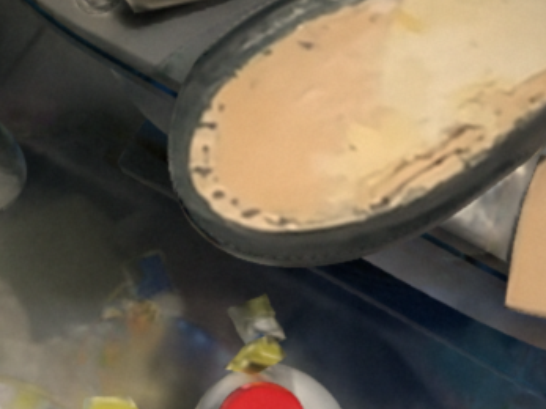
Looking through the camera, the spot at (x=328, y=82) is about 0.31m away.
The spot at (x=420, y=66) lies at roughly 0.32m from the camera.
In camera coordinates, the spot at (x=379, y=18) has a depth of 0.33m.
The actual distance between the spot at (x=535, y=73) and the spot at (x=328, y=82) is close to 0.07m.
